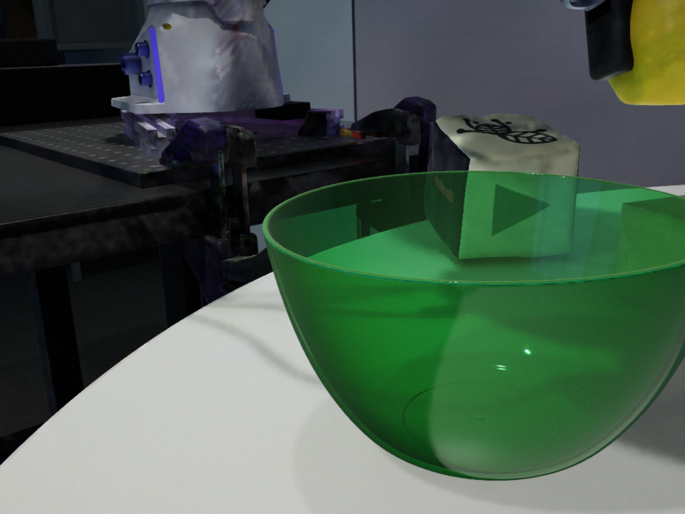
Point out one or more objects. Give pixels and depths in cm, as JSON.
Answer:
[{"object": "green bowl", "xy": [481, 291], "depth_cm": 17.0}]

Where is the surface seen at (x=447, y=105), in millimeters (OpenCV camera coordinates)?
(269, -387, 1779)

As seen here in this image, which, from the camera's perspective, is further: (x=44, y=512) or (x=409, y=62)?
(x=409, y=62)

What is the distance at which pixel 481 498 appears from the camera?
22.3 centimetres

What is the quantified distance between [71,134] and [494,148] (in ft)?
2.025

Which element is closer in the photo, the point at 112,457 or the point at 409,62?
the point at 112,457

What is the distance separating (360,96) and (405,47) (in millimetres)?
229

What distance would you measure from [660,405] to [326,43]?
1.962m

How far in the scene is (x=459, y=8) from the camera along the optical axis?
66.46 inches

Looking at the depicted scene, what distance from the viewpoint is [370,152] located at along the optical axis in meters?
0.718

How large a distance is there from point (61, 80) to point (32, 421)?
0.997 m

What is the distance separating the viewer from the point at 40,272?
4.529ft

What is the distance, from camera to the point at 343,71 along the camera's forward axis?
2065 millimetres

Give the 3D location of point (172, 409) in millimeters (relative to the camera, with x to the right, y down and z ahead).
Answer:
(-70, 63, 287)

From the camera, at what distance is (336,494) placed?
22.8cm

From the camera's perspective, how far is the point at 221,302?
0.407 metres

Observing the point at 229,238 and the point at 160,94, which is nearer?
the point at 229,238

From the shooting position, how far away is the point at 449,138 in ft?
1.475
